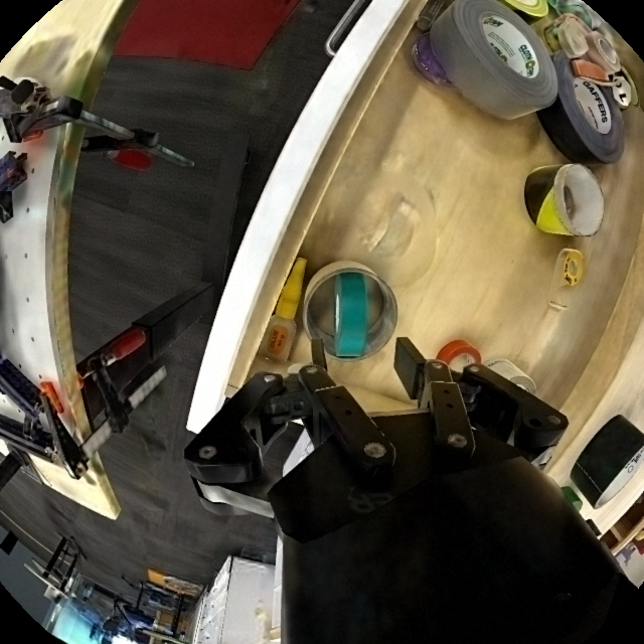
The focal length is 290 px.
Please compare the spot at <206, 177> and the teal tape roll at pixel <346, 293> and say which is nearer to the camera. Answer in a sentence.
In the depth comparison of the spot at <206, 177> and the teal tape roll at pixel <346, 293>, the closer one is the teal tape roll at pixel <346, 293>.

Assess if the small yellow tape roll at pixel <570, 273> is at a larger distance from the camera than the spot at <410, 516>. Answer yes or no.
yes

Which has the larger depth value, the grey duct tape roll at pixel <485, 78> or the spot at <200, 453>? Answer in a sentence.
Between the grey duct tape roll at pixel <485, 78> and the spot at <200, 453>, the more distant from the lens is the grey duct tape roll at pixel <485, 78>.

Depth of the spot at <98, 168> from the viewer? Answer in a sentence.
By my estimate, the spot at <98, 168> is 801 mm from the camera.

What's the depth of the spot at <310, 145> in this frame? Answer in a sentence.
The estimated depth of the spot at <310, 145> from the camera is 140 mm.

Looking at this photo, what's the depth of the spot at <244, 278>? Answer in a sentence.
In this image, the depth of the spot at <244, 278> is roughly 164 mm.

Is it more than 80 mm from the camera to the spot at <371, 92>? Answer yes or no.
yes

